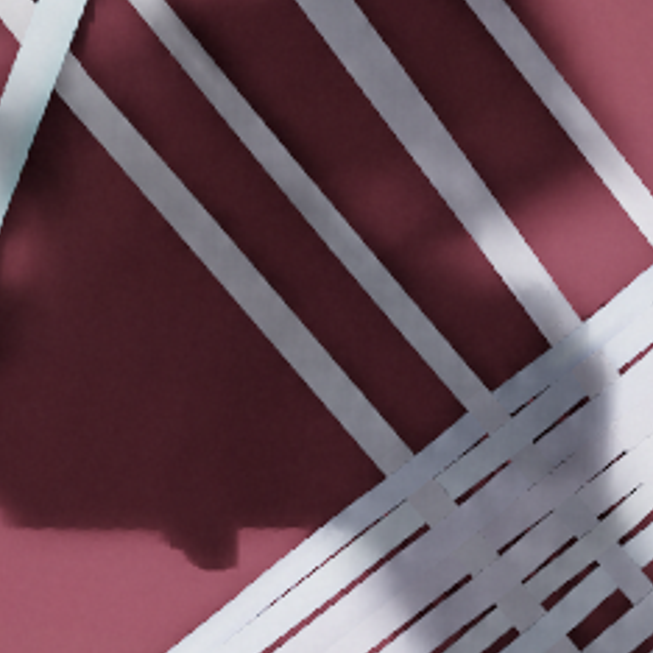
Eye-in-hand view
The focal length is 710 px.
The depth of point (48, 166) is 20 cm.
In the depth comparison of point (124, 581) and point (481, 15), the closer one is point (481, 15).
Measured from the camera, point (196, 207) is 19 cm away.
The 3D distance between point (481, 15) and point (124, 581) comes to 18 cm.
Point (51, 48) has a depth from the camera of 18 cm.
